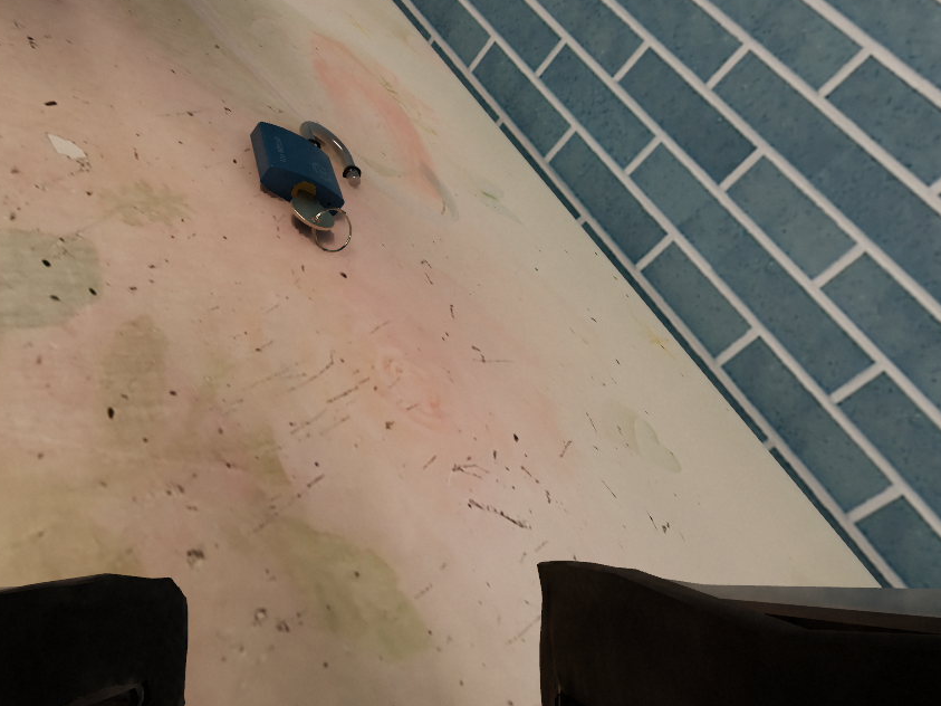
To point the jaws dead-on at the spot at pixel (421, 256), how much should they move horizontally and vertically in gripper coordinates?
Right: 0.4 centimeters, up: 6.3 centimeters.
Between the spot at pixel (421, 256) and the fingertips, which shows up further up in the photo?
The spot at pixel (421, 256).
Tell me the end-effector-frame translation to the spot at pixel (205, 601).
Left: 4.1 centimeters, down: 2.5 centimeters, forward: 7.2 centimeters.
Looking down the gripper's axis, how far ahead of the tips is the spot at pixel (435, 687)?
~9.3 centimeters.
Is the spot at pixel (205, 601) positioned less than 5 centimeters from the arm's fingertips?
No.
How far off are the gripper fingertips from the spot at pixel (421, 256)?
~26.7 centimeters.
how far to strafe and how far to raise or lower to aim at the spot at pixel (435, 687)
Right: 1.0 centimeters, down: 5.6 centimeters.
